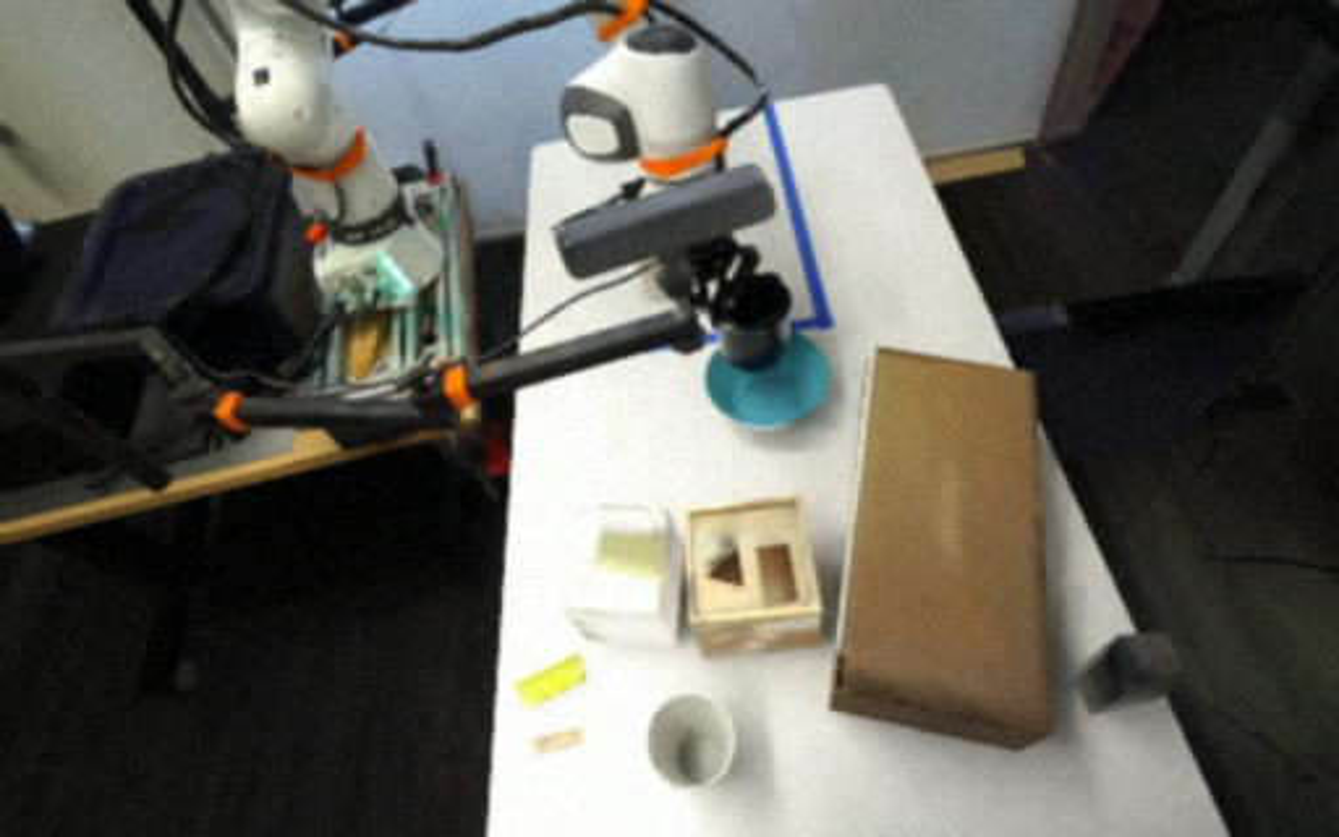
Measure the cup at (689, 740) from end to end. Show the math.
Physical size ≈ 10.6 cm
Endpoints: (689, 690), (689, 792)
Apparent size = 792 − 690 = 102 px
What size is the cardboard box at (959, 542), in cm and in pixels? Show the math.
Physical size ≈ 43.3 cm
Endpoints: (939, 734), (978, 364)
Apparent size = √((978 − 939)² + (734 − 364)²) = 372 px
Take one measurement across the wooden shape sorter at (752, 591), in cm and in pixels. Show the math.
Physical size ≈ 18.4 cm
Endpoints: (744, 500), (758, 653)
Apparent size = √((758 − 744)² + (653 − 500)²) = 154 px
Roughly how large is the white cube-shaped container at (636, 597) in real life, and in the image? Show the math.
Physical size ≈ 17.3 cm
Endpoints: (618, 643), (624, 505)
Apparent size = √((624 − 618)² + (643 − 505)²) = 138 px
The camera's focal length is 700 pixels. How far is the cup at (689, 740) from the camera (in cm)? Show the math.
Distance from the camera = focal length × physical size / apparent size = 700 × 10.6 / 102 = 72.7 cm
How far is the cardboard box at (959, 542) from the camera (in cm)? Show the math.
Distance from the camera = focal length × physical size / apparent size = 700 × 43.3 / 372 = 81.5 cm
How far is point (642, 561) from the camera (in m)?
0.793
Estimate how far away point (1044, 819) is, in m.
0.712
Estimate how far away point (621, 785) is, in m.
0.787
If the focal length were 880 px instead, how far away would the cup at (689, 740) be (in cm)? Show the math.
Distance from the camera = focal length × physical size / apparent size = 880 × 10.6 / 102 = 91.5 cm
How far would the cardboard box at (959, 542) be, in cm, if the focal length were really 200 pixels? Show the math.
Distance from the camera = focal length × physical size / apparent size = 200 × 43.3 / 372 = 23.3 cm
